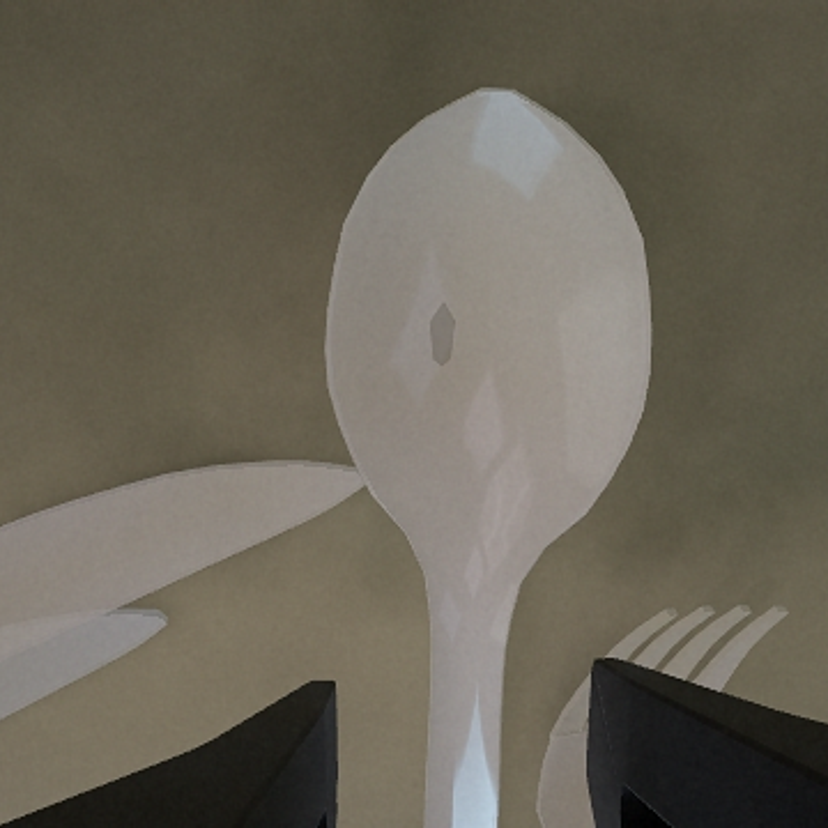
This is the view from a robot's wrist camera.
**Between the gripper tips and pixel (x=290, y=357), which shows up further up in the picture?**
Pixel (x=290, y=357) is further up in the picture.

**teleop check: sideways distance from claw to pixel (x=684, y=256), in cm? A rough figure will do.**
Right by 2 centimeters.

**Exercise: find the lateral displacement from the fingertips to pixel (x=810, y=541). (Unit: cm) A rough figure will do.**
Right by 5 centimeters.

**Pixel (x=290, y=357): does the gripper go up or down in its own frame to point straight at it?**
Move the gripper up.

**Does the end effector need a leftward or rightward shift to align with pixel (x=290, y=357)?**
Left.

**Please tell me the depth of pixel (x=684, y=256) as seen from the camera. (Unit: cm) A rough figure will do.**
10 centimeters.

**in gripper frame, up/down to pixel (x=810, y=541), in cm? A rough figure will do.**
Up by 1 centimeter.

